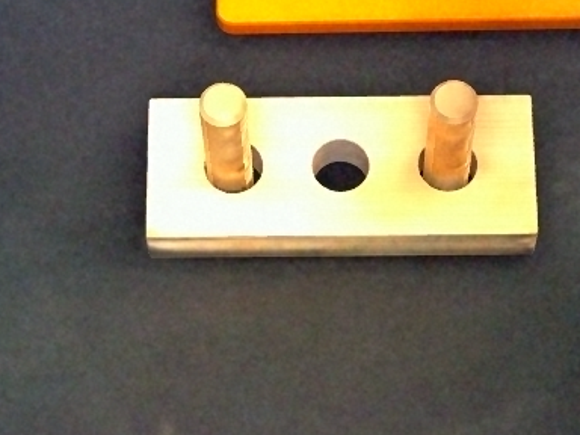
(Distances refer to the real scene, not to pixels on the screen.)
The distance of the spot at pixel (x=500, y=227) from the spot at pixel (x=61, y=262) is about 8.6 centimetres.
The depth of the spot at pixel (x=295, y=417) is 42.9 centimetres.
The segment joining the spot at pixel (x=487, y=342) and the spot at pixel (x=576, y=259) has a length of 2.5 centimetres.
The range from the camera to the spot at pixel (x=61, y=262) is 44.2 centimetres.
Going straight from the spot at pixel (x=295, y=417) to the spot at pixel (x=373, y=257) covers 3.6 centimetres.
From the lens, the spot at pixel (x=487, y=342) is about 43.4 centimetres away.
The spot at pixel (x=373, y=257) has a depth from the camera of 44.1 centimetres.
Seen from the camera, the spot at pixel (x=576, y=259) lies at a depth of 44.0 centimetres.
